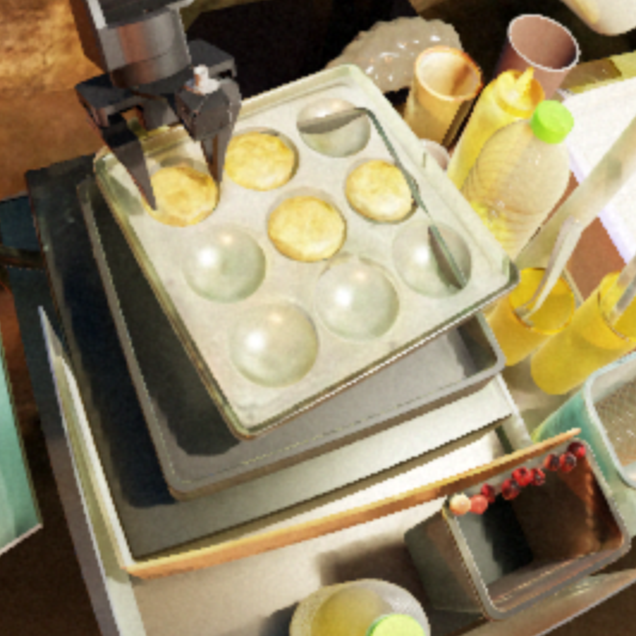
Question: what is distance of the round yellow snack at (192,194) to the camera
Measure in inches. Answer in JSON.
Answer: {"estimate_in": 21.7}

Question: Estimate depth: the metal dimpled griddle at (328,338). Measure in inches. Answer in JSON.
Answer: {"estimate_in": 20.7}

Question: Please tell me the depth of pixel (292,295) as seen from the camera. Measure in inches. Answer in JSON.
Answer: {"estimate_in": 21.0}

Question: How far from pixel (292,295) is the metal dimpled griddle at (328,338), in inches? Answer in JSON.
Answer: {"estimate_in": 1.6}

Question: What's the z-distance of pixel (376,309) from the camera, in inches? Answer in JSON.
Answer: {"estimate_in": 21.9}

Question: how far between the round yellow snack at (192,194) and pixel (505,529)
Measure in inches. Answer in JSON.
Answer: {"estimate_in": 15.6}

